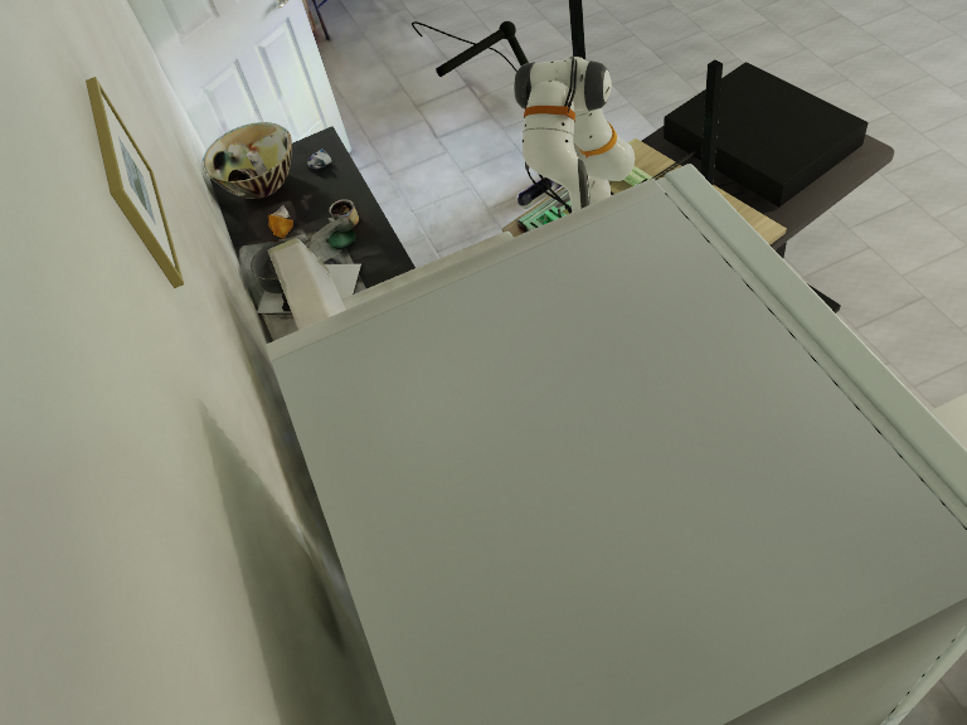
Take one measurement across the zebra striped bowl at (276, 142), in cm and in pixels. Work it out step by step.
True size ≈ 31.5 cm
Edge pixels: (203, 160), (290, 160)
Size in the image = 290 − 203 = 87 px
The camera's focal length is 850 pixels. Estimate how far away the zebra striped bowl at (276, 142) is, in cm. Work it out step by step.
Depth = focal length × true size / size in the image = 850 × 31.5 / 87 = 307.8 cm
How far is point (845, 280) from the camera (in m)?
3.31
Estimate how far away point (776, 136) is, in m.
2.58
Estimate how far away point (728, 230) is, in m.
1.28
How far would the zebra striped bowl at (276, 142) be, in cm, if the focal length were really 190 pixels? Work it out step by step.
Depth = focal length × true size / size in the image = 190 × 31.5 / 87 = 68.8 cm
